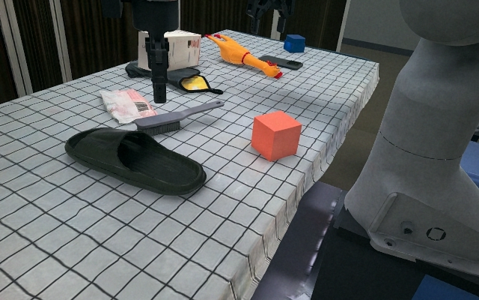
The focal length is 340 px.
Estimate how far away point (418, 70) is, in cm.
42.7
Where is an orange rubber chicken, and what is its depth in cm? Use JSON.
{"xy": [229, 52], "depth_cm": 114.2}
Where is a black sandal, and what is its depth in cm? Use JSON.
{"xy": [118, 160], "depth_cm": 55.3}
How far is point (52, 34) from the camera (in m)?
1.403
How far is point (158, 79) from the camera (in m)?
0.559
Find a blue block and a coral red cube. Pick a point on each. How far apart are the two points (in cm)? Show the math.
Blue block: pixel (297, 40), depth: about 133.2 cm
Coral red cube: pixel (284, 130), depth: about 64.3 cm
Offset in the image plane: about 41.5 cm
Depth offset = 133.2 - 64.3 = 68.9 cm
Total distance = sqrt(offset in the image plane^2 + depth offset^2) = sqrt(41.5^2 + 68.9^2) = 80.4 cm
